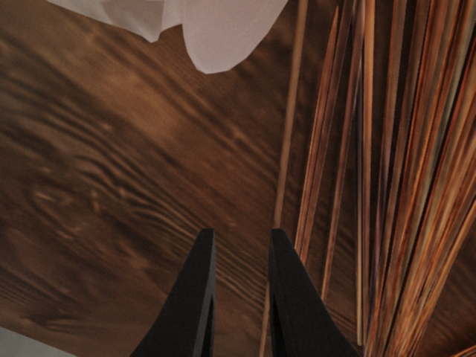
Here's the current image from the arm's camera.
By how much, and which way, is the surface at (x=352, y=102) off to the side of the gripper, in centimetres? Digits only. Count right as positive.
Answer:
3.4
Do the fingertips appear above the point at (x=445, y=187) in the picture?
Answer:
No.
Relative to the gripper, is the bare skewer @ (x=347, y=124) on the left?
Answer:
No.
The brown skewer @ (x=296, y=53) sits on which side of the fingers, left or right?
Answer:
right
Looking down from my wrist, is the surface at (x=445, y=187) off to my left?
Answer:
No.
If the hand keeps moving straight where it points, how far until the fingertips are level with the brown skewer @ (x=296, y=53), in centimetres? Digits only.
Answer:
4.6
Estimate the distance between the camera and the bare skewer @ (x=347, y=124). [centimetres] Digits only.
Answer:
13.4
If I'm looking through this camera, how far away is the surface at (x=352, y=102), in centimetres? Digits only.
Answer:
12.8
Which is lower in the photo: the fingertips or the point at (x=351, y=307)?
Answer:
The point at (x=351, y=307).
